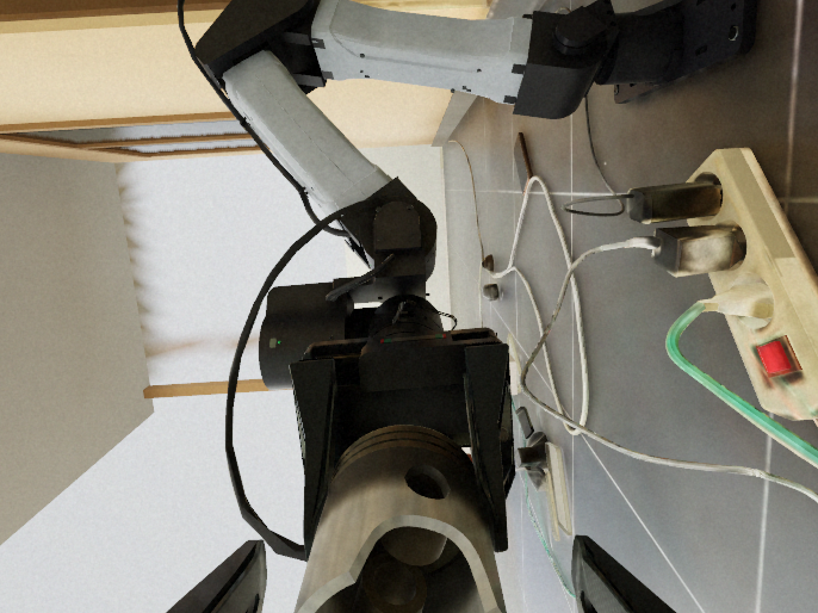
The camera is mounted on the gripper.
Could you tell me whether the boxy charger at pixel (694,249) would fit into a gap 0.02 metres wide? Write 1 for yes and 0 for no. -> 0
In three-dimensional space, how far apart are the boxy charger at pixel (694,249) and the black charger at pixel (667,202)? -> 0.042 metres
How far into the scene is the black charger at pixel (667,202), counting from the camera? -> 0.320 metres
